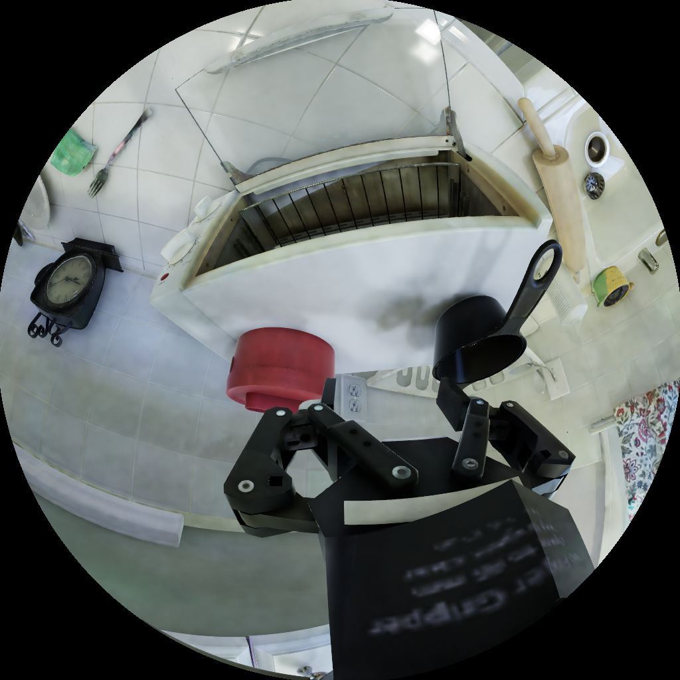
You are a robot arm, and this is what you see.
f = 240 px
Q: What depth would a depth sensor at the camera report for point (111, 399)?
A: Roughly 27.5 centimeters.
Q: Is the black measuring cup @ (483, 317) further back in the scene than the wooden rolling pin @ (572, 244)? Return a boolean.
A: false
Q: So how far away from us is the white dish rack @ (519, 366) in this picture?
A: About 58.0 centimeters.
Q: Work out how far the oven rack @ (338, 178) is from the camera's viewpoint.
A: About 20.8 centimeters.
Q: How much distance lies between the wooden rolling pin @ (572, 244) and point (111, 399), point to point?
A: About 85.8 centimeters.
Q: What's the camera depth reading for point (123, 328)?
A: About 33.1 centimeters.
